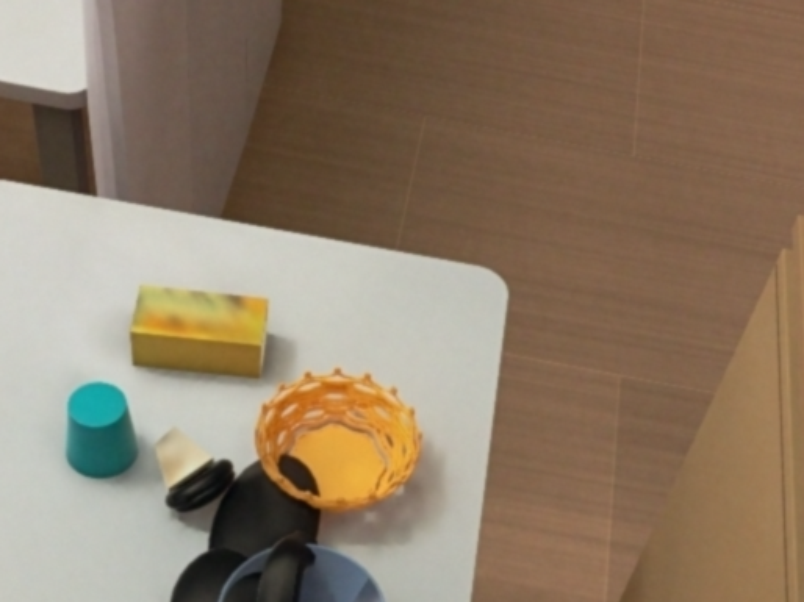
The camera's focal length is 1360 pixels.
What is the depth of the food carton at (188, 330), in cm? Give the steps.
Real size: about 12.9 cm
Endpoints: (131, 324), (265, 339)
Size in the image = sqrt((265 - 131)^2 + (339 - 324)^2) = 135 px
Distance from the camera = focal length * real size / size in the image = 1360 * 12.9 / 135 = 130.0 cm
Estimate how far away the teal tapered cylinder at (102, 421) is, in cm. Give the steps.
Real size: about 9.1 cm
Endpoints: (102, 381), (102, 478)
Size in the image = 478 - 381 = 97 px
Distance from the camera = focal length * real size / size in the image = 1360 * 9.1 / 97 = 127.6 cm
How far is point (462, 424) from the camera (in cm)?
135.7
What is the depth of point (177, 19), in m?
1.873
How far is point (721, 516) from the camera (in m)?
1.304
